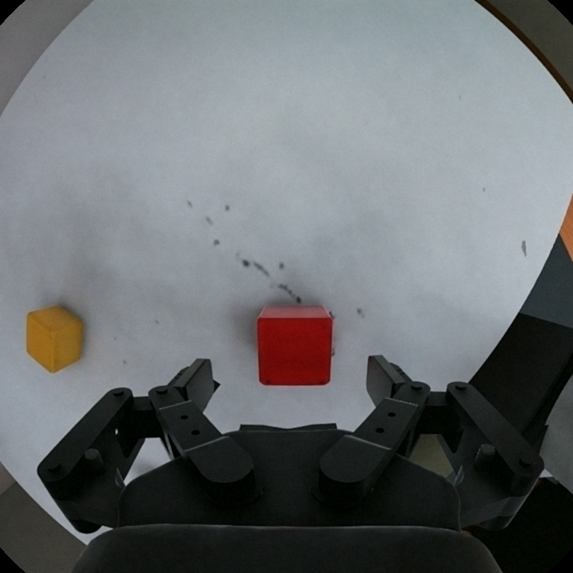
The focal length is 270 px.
Prompt: I'd like to know the distance between the yellow block located at (53, 332) and the red block located at (292, 330). In cm, please. Roughly is fine. Number only.
Response: 22

Prompt: I'd like to know the distance between the spot at pixel (250, 367) and the spot at pixel (157, 459). In cm, please. Roughly is fine. Number only.
Response: 18

Prompt: I'd like to know the distance between the spot at pixel (171, 335) and the spot at pixel (98, 351). In cm, please. Roughly is fine. Number only.
Response: 10

Prompt: I'd like to know the distance between the spot at pixel (392, 248) and the spot at pixel (91, 400). In cm, please. Roughly is fine. Number only.
Response: 35

Prompt: Does the gap between the lens and the spot at pixel (171, 335) exceed 40 cm? True or false?
Response: False.

Prompt: Estimate how far from the lens the yellow block located at (53, 332) is. In cm, please. Roughly is fine. Number only.
Response: 17

Prompt: Range to the red block located at (292, 330) (cm)? Roughly is fine. Number only.
Response: 17

Prompt: does the spot at pixel (250, 367) sit further than 40 cm away from the lens
True or false?
Response: False.

